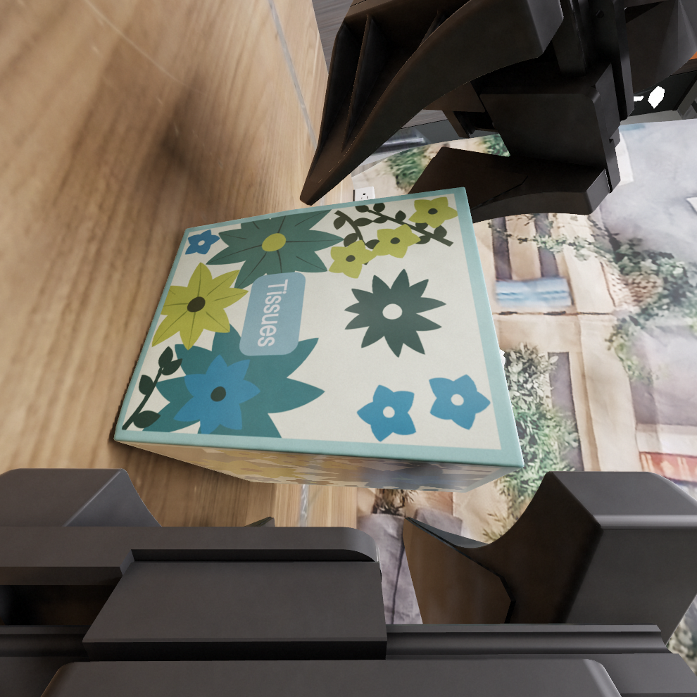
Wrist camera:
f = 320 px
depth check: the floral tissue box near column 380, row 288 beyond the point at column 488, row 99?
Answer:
Nope.
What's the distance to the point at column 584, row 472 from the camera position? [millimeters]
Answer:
Approx. 52mm.
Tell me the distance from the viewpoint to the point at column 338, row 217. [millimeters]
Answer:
Approx. 138mm.
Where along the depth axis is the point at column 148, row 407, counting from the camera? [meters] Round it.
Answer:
Approx. 0.11m.
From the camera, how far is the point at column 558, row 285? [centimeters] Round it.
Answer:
Approx. 58cm.
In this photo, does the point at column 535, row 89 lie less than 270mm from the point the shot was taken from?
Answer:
Yep.
